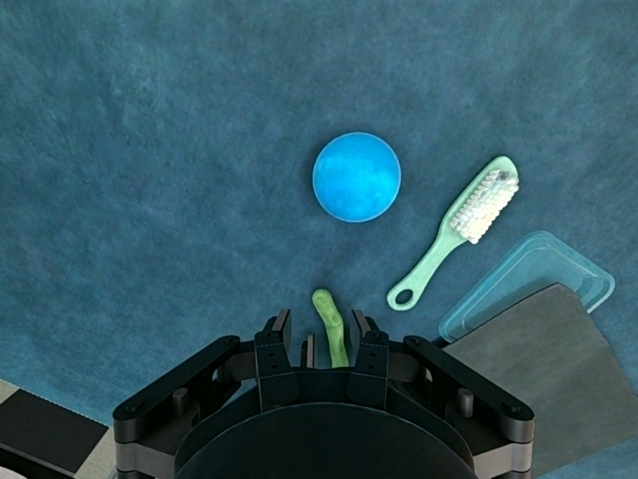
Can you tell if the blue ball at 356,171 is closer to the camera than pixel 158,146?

Yes.

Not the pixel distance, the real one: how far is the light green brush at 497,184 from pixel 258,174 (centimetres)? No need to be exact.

19

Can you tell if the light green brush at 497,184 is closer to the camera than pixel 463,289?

Yes.

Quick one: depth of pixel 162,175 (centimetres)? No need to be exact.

22

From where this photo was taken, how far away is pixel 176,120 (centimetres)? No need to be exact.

20

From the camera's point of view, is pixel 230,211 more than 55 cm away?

No.

